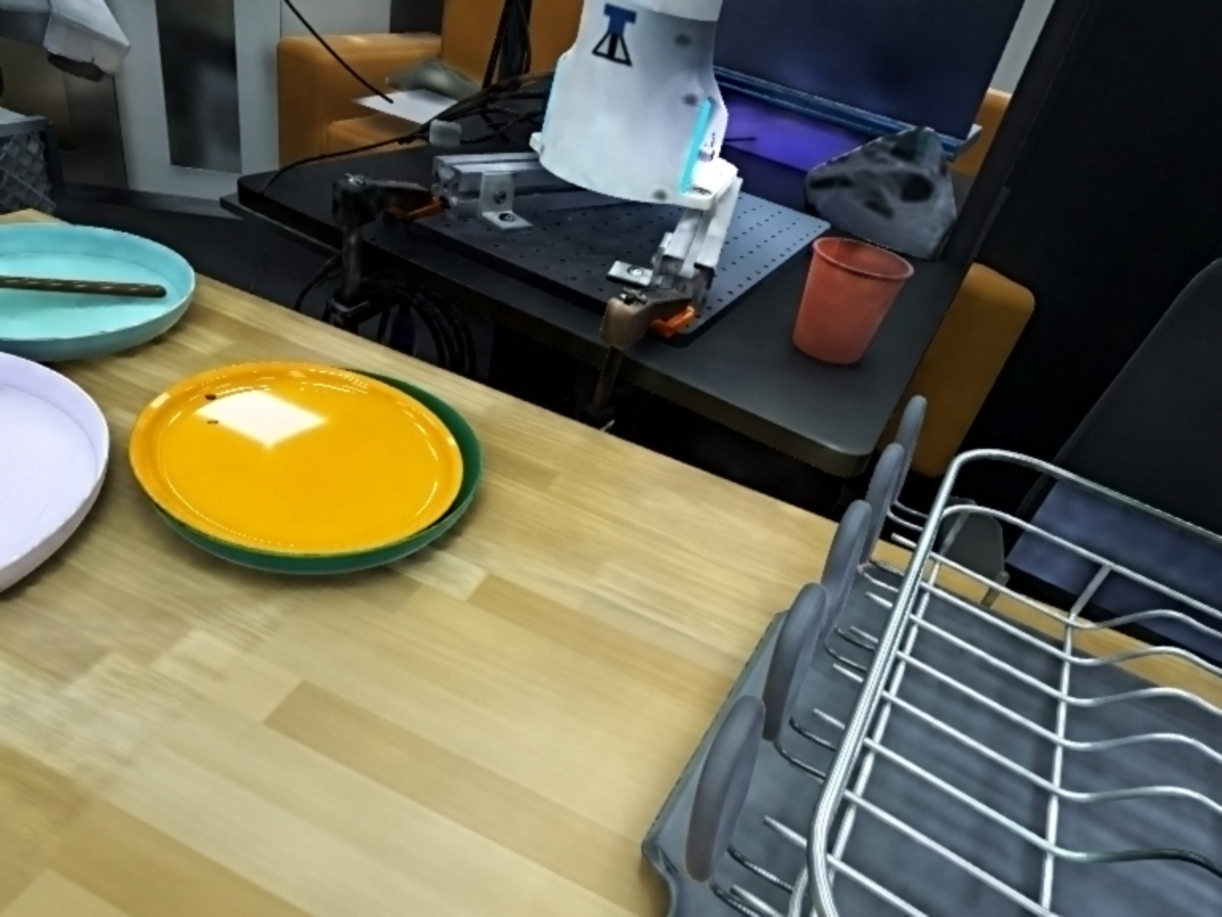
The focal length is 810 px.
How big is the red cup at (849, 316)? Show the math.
True size: about 10.3 cm
Edge pixels: (840, 364), (865, 243)
Size in the image = sqrt((865 - 840)^2 + (364 - 243)^2) = 124 px
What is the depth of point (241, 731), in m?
0.34
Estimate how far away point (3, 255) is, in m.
0.60
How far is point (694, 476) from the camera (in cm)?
56.0
